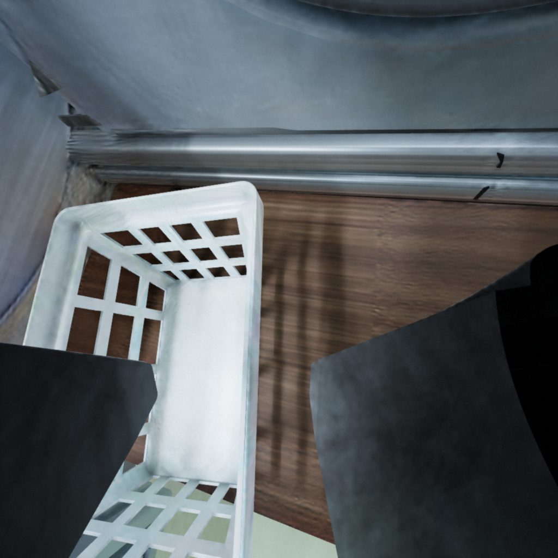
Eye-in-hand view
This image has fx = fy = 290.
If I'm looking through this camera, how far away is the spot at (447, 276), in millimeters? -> About 147 millimeters.
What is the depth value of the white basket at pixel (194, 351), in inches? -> Roughly 7 inches.
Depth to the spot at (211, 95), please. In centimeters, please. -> Maybe 13 centimeters.
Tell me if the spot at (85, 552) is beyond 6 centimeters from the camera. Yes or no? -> Yes
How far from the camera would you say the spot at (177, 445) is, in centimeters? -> Close to 16 centimeters.
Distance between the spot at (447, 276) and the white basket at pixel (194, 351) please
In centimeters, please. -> roughly 14 centimeters
